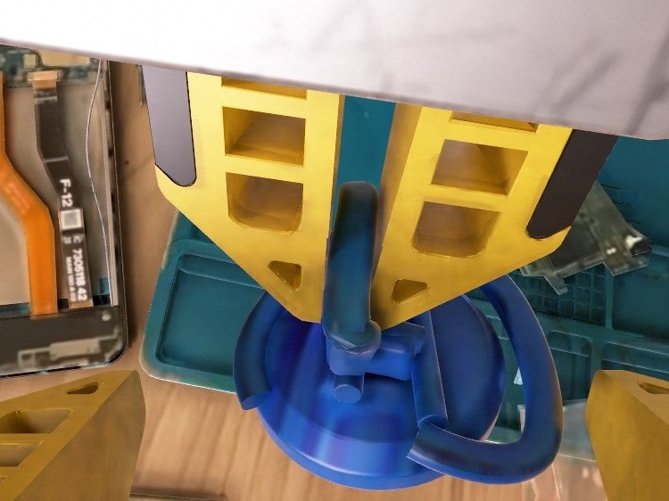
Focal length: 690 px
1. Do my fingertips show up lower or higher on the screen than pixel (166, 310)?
In the picture, the fingertips appear lower than pixel (166, 310).
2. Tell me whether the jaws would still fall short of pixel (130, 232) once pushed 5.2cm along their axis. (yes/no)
yes
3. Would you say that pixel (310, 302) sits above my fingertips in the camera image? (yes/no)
Yes.
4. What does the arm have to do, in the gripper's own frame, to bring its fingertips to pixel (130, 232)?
Move the gripper 3.3in left, 1.2in down and 4.7in forward.
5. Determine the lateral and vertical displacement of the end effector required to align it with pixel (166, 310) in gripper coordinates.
To line the gripper up with pixel (166, 310) in its own frame, it should move 2.6in left and 2.0in down.
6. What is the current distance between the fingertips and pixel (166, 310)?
That's about 5.0in.
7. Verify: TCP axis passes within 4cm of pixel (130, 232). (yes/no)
no
